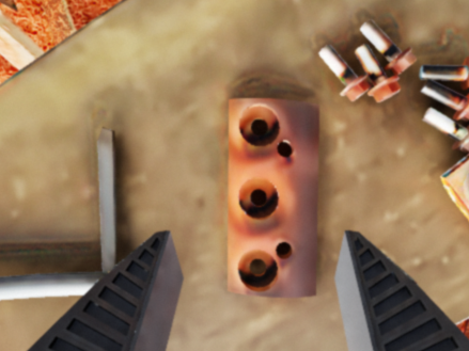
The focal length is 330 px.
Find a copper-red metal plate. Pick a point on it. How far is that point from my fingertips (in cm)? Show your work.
Where the fingertips would meet: at (258, 247), depth ~ 11.7 cm
Copper-red metal plate: at (298, 213), depth ~ 12.6 cm
Ahead = object depth - fingertip depth = 12.6 - 11.7 = 0.9 cm
Right of the fingertips ~ 1.5 cm
Down from the fingertips ~ -1.0 cm
Straight-line distance = sqrt(ahead**2 + right**2 + down**2) = sqrt(0.9**2 + 1.5**2 + (-1.0)**2) = 2.0 cm
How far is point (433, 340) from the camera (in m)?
0.080
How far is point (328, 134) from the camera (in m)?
0.132
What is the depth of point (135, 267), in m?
0.097
